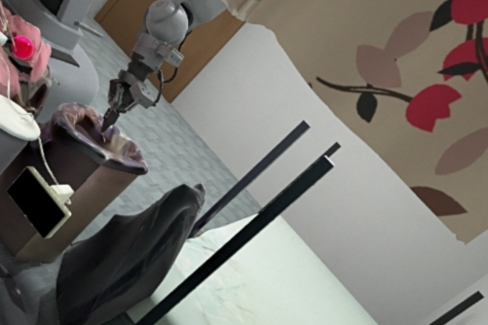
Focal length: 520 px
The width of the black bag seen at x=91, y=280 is 40 cm.
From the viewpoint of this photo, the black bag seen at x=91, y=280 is 121 cm away.
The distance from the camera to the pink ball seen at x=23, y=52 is 126 cm.
